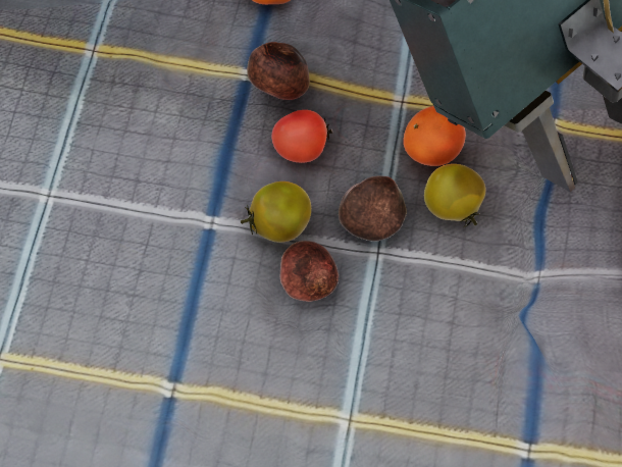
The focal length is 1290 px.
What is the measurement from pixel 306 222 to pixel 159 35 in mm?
180

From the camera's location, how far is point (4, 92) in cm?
84.5

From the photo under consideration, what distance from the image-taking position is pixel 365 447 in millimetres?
745

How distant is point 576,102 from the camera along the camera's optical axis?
2.796ft

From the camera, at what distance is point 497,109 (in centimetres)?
65.7

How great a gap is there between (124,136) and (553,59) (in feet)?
0.98

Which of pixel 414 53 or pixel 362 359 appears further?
pixel 362 359

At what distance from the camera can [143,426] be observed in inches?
29.40

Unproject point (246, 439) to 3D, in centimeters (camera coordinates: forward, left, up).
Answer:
(74.8, 3.8, -12.0)

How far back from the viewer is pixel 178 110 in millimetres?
840

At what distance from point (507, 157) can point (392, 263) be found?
0.354 ft

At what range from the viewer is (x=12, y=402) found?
0.75 metres

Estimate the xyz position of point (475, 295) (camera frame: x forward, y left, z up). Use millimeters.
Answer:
(793, -101, -38)

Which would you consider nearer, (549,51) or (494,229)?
(549,51)

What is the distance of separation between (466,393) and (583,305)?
94 millimetres

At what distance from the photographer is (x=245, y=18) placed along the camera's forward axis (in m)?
0.87

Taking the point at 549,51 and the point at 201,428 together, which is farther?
the point at 201,428
